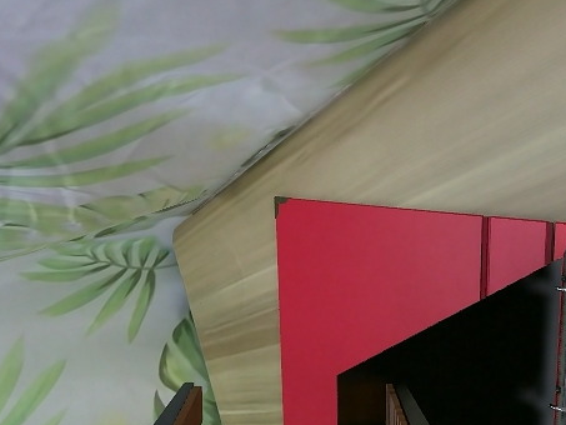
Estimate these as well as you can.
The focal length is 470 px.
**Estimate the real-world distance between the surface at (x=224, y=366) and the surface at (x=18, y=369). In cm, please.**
About 26.8 centimetres.

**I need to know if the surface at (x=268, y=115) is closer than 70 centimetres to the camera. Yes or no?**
Yes.

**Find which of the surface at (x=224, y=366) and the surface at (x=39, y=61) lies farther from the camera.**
The surface at (x=224, y=366).

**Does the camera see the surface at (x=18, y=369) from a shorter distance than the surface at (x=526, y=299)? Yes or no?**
No.

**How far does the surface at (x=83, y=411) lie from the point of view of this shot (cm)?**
About 65.3 centimetres.

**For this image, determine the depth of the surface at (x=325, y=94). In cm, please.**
About 46.0 centimetres.

